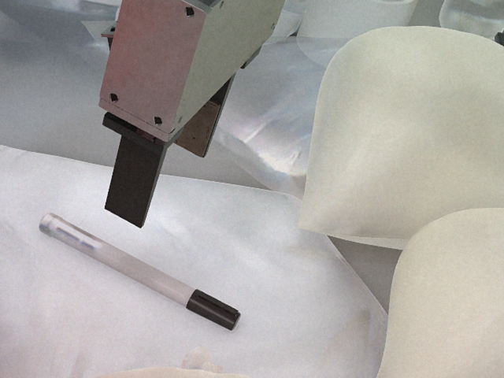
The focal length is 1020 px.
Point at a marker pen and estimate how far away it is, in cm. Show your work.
Location: (75, 241)
Edges: (41, 219), (190, 297)
Size in pixels = √((190 − 41)² + (297 − 219)²) = 168 px
True size ≈ 11.6 cm
Depth = focal length × true size ÷ size in pixels = 1020 × 11.6 ÷ 168 = 70.4 cm
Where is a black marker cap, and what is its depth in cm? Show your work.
Location: (216, 313)
Edges: (189, 297), (237, 321)
Size in pixels = √((237 − 189)² + (321 − 297)²) = 54 px
True size ≈ 3.6 cm
Depth = focal length × true size ÷ size in pixels = 1020 × 3.6 ÷ 54 = 68.0 cm
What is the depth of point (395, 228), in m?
0.755
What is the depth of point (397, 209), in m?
0.750
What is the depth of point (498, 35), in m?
1.080
